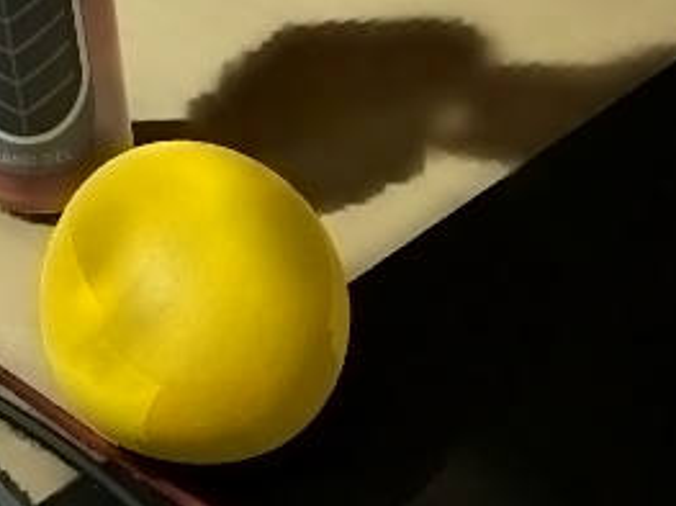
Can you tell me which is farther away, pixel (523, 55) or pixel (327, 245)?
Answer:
pixel (523, 55)
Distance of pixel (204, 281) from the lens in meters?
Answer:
about 0.352 m
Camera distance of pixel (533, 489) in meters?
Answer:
about 0.371 m
